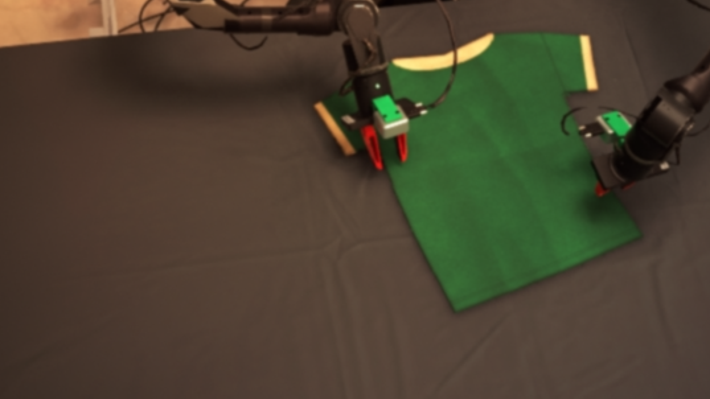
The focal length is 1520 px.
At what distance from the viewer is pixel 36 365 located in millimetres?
2142

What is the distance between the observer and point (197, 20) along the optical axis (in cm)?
217.2

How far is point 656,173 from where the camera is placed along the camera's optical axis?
2.213 meters

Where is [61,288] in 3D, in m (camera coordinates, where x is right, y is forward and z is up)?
(-0.426, 2.208, -0.130)

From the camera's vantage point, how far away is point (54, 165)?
2321 millimetres

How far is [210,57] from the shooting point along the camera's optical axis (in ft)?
7.992

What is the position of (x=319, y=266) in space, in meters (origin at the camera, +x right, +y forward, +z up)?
(-0.053, 2.233, -0.098)

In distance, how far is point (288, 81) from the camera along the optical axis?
2.413 meters

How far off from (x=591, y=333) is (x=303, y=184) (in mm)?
489

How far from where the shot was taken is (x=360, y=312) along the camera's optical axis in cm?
219.3

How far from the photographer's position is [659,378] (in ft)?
7.032

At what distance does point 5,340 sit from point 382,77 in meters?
0.663

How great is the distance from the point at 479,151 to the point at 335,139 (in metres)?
0.224

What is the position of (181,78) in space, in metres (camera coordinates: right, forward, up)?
(-0.275, 2.413, 0.192)

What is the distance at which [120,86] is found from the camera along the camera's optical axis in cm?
240.3

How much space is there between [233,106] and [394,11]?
1.056 feet

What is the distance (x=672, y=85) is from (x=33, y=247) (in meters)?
0.952

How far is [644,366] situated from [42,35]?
6.461 ft

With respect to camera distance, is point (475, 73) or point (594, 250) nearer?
point (594, 250)

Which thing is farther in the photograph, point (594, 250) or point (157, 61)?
point (157, 61)
